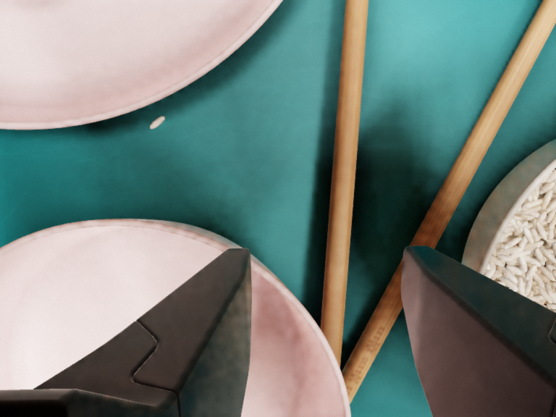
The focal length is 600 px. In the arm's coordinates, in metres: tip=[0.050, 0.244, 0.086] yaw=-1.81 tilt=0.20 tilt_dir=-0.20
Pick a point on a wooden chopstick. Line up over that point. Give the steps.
Wooden chopstick: pixel (525, 61)
Going straight down, the gripper lands at: (308, 192)
Error right in the image ≈ 0.064 m
Error up in the image ≈ 0.039 m
Image right, in the arm's axes = (cos(yaw), sin(yaw)) = (cos(-1.81), sin(-1.81)) = (-0.237, -0.972)
Image up, in the arm's axes = (-sin(yaw), cos(yaw)) = (0.972, -0.237)
Move = error right × image right + error up × image up = 0.064 × (-0.237, -0.972) + 0.039 × (0.972, -0.237) = (0.023, -0.071) m
Goal = tip + move = (0.050, 0.244) + (0.023, -0.071) = (0.073, 0.173) m
Distance to move = √(0.023² + (-0.071)²) = 0.075 m
Lined up before the move (within 0.02 m)? 0.075 ≥ 0.02, so no
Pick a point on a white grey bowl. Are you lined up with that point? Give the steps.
White grey bowl: pixel (477, 242)
Going straight down, the gripper lands at: (308, 192)
Error right in the image ≈ 0.045 m
Error up in the image ≈ -0.010 m
Image right, in the arm's axes = (cos(yaw), sin(yaw)) = (cos(-1.81), sin(-1.81)) = (-0.237, -0.972)
Image up, in the arm's axes = (-sin(yaw), cos(yaw)) = (0.972, -0.237)
Move = error right × image right + error up × image up = 0.045 × (-0.237, -0.972) + (-0.010) × (0.972, -0.237) = (-0.020, -0.041) m
Goal = tip + move = (0.050, 0.244) + (-0.020, -0.041) = (0.030, 0.203) m
Distance to move = √((-0.020)² + (-0.041)²) = 0.046 m
Lined up (within 0.02 m)? 0.046 ≥ 0.02, so no
